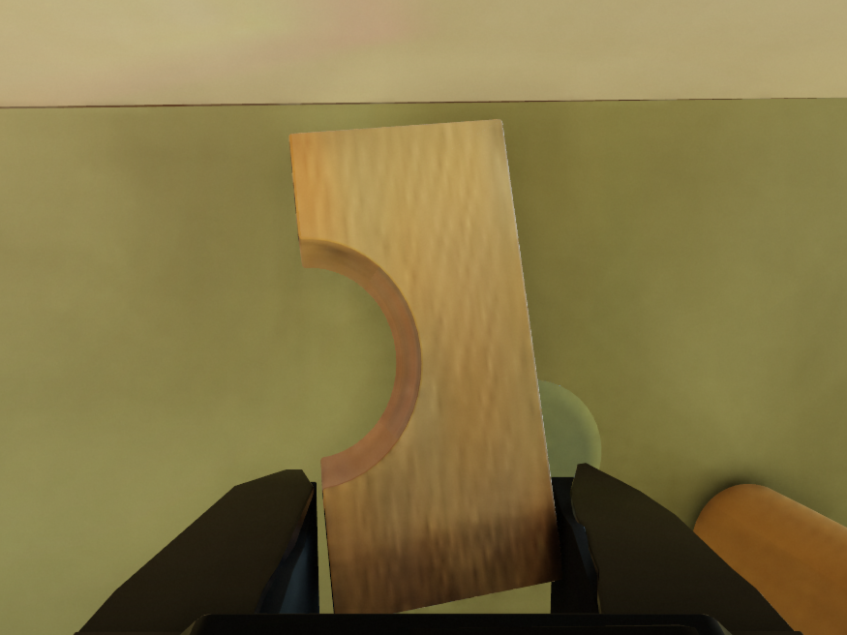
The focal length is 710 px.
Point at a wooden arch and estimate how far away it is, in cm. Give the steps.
Location: (424, 503)
Edge pixels: (403, 125), (449, 601)
Span in the image = sqrt((449 - 403)^2 + (601 - 125)^2) = 478 px
True span ≈ 6.1 cm
Distance = focal length * true span / span in the image = 710 * 6.1 / 478 = 9.1 cm
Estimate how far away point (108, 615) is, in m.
0.07
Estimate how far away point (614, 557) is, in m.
0.08
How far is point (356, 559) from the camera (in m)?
0.09
